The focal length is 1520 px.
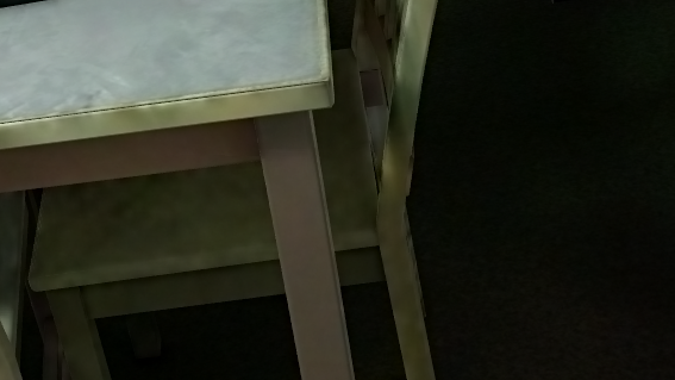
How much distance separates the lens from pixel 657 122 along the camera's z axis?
2.573m

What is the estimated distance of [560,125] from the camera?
2600 mm

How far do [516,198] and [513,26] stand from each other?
543 millimetres

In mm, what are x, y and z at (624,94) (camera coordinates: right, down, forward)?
(489, -164, 2652)

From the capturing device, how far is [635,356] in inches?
83.68

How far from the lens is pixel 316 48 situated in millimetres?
1404

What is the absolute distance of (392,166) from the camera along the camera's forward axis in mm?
1617

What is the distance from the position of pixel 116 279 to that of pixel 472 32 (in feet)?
4.467

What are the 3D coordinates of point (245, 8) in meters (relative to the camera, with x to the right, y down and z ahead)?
(-0.090, -0.178, 1.484)

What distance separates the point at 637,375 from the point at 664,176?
45.9cm

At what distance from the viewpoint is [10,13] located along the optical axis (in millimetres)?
1543

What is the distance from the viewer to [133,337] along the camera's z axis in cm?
221.3

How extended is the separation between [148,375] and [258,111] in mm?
927

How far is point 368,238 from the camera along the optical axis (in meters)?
1.673

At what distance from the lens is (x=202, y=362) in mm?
2217

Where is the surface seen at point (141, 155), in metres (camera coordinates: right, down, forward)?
(-0.187, -0.033, 1.434)
